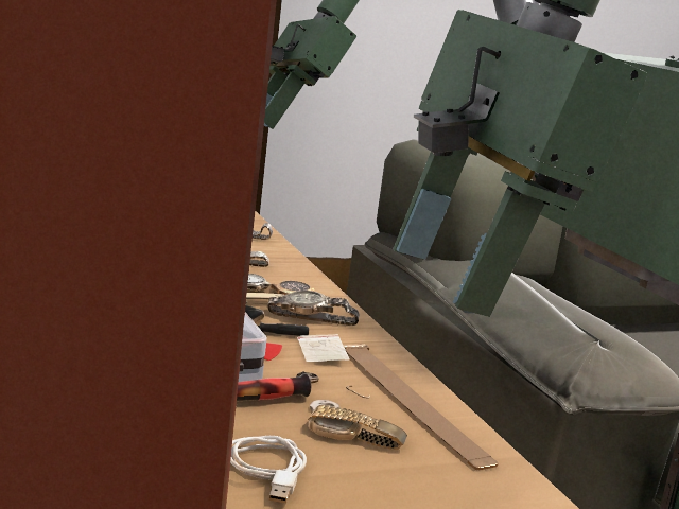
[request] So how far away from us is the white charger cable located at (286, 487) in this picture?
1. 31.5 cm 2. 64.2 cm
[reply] 2
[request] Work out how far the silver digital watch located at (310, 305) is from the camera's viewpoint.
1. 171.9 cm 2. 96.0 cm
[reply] 2
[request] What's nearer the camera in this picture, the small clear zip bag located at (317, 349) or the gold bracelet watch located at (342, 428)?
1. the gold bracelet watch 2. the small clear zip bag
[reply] 1
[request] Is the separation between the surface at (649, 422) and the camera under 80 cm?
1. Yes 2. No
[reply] 2
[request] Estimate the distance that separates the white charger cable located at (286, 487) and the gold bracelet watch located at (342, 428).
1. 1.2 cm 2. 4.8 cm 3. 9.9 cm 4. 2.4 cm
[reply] 3
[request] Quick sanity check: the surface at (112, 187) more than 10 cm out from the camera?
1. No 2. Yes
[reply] 2
